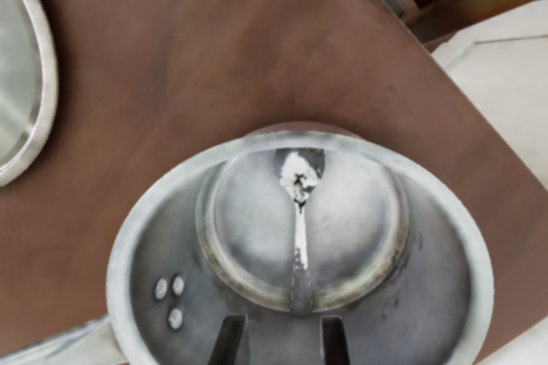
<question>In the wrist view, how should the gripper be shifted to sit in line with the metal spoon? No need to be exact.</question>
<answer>Right by 0 cm, up by 3 cm.</answer>
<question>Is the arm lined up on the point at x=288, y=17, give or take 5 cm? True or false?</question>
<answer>False.</answer>
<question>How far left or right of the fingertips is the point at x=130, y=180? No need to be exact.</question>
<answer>Left by 11 cm.</answer>
